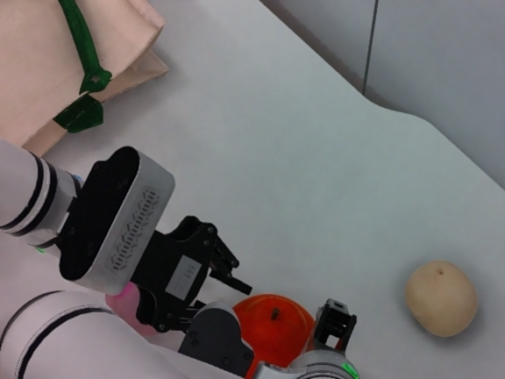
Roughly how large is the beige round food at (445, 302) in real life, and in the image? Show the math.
Actual span ≈ 6.0 cm
Edge pixels: (418, 268), (465, 327)
Apparent span = sqrt((465 - 418)^2 + (327 - 268)^2) = 75 px
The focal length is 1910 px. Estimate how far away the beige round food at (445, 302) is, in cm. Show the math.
Distance = focal length * actual span / apparent span = 1910 * 6.0 / 75 = 152.8 cm
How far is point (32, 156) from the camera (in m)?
1.31
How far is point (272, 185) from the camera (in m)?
1.60
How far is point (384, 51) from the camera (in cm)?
161.8
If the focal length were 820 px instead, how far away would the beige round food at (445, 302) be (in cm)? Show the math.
Distance = focal length * actual span / apparent span = 820 * 6.0 / 75 = 65.6 cm
